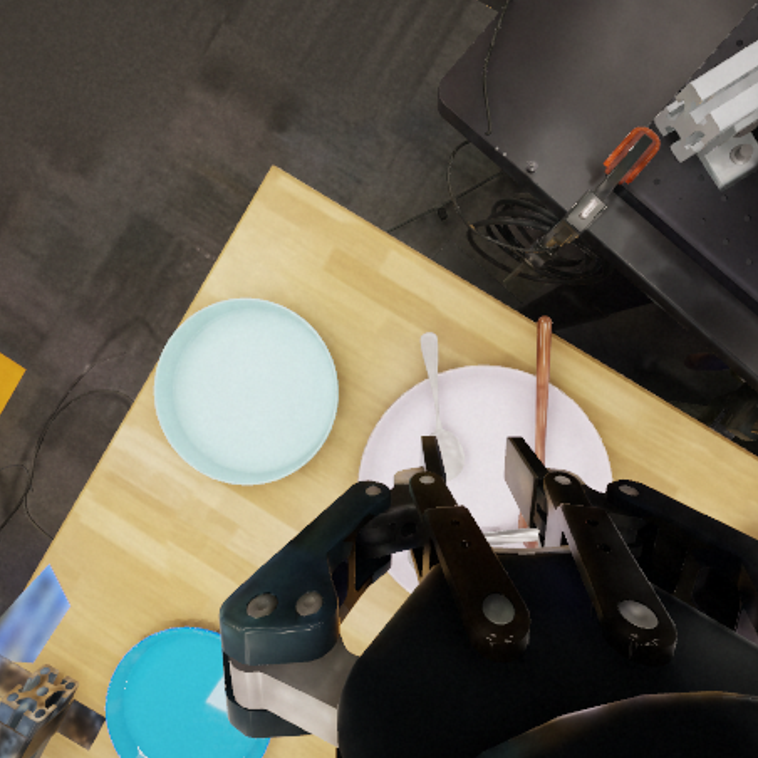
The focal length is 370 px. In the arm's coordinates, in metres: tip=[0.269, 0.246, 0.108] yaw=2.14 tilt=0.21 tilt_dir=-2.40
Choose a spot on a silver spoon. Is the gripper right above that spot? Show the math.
Silver spoon: pixel (450, 458)
Going straight down, the gripper lands at: (440, 406)
Offset right in the image ~ 0.009 m
Offset up in the image ~ -0.052 m
Image right, in the arm's axes = (cos(yaw), sin(yaw)) = (cos(2.14), sin(2.14)) = (-0.539, 0.842)
Image up, in the arm's axes = (-sin(yaw), cos(yaw)) = (-0.842, -0.539)
Move = offset right * image right + offset up * image up = 0.009 * (-0.539, 0.842) + (-0.052) * (-0.842, -0.539) = (0.039, 0.036) m
New position = tip + move = (0.269, 0.246) + (0.039, 0.036) = (0.308, 0.282) m
Distance to move = sqrt(0.039**2 + 0.036**2) = 0.053 m
Lined up (within 0.02 m)? 0.053 >= 0.02, so no
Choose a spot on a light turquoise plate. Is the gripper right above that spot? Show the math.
Light turquoise plate: pixel (233, 389)
Going straight down, the gripper lands at: (440, 406)
Offset right in the image ~ -0.214 m
Offset up in the image ~ 0.018 m
Image right, in the arm's axes = (cos(yaw), sin(yaw)) = (cos(2.14), sin(2.14)) = (-0.539, 0.842)
Image up, in the arm's axes = (-sin(yaw), cos(yaw)) = (-0.842, -0.539)
Move = offset right * image right + offset up * image up = -0.214 * (-0.539, 0.842) + 0.018 * (-0.842, -0.539) = (0.100, -0.190) m
New position = tip + move = (0.269, 0.246) + (0.100, -0.190) = (0.369, 0.056) m
Distance to move = sqrt(0.100**2 + (-0.190)**2) = 0.215 m
Lined up (within 0.02 m)? 0.215 >= 0.02, so no
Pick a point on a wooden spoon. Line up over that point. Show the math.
Wooden spoon: pixel (542, 363)
Going straight down, the gripper lands at: (440, 406)
Offset right in the image ~ 0.092 m
Offset up in the image ~ 0.044 m
Image right, in the arm's axes = (cos(yaw), sin(yaw)) = (cos(2.14), sin(2.14)) = (-0.539, 0.842)
Image up, in the arm's axes = (-sin(yaw), cos(yaw)) = (-0.842, -0.539)
Move = offset right * image right + offset up * image up = 0.092 * (-0.539, 0.842) + 0.044 * (-0.842, -0.539) = (-0.087, 0.054) m
New position = tip + move = (0.269, 0.246) + (-0.087, 0.054) = (0.182, 0.300) m
Distance to move = sqrt((-0.087)**2 + 0.054**2) = 0.102 m
Lined up to begin with (within 0.02 m)? 0.102 >= 0.02, so no
